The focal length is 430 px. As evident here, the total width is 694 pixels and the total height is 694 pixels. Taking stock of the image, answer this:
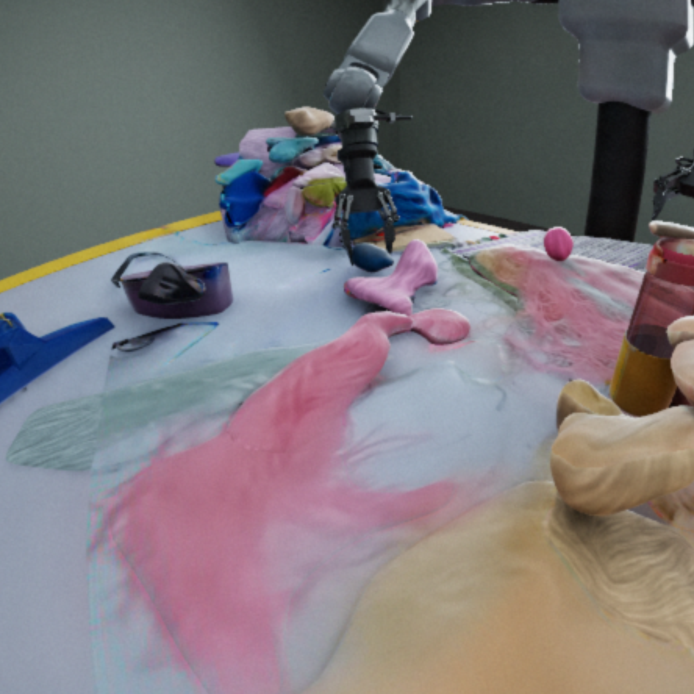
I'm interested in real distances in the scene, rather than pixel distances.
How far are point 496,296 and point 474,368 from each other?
0.205 metres

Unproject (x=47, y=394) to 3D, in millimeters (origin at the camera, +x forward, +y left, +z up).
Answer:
(460, 386, -67)

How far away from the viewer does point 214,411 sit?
1.401 feet

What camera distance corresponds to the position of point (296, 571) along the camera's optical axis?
0.266m

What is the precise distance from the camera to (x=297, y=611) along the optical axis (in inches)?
9.57

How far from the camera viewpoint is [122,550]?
0.917 ft

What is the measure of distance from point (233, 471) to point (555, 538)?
10.03 inches

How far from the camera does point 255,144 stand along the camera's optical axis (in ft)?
3.105

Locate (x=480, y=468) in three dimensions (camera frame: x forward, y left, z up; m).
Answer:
(0.340, -0.110, -0.104)

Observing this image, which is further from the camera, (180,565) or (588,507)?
(180,565)

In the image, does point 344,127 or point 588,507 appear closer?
point 588,507

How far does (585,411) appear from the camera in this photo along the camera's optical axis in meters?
0.304

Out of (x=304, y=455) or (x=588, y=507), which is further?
(x=304, y=455)

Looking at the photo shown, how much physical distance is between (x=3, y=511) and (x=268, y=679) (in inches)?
11.68

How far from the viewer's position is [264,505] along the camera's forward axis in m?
0.319

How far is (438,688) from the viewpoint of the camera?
17.7 cm

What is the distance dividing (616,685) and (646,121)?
996mm
